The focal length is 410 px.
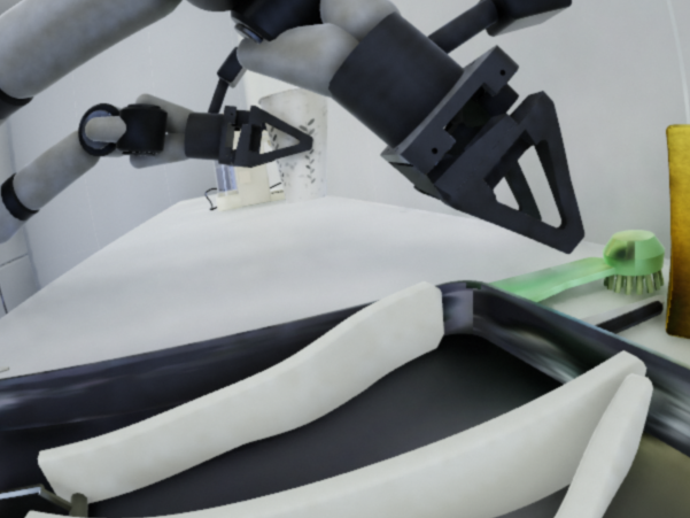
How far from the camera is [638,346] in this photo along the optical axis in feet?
0.346

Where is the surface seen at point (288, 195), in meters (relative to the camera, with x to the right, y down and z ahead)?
(-0.066, -0.074, 0.479)

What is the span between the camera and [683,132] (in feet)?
0.405

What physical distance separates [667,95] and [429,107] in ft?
0.628

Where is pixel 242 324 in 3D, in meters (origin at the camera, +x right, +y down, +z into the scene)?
(-0.066, 0.043, 0.260)

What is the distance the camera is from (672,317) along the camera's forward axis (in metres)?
0.148

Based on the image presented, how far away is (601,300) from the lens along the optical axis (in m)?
0.208

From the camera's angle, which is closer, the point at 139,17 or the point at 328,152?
the point at 139,17

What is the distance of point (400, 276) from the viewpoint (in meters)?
0.315

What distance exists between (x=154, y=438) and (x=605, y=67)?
359mm

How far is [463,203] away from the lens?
0.165 m

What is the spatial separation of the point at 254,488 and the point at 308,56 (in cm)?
18.0

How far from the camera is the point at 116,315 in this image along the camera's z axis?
1.022 feet

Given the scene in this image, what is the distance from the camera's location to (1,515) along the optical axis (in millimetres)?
87

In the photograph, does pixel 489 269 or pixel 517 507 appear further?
pixel 489 269

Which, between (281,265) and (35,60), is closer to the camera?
(35,60)

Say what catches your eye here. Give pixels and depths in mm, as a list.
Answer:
- green brush (621, 253): 202 mm

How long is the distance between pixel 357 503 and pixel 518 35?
15.73 inches
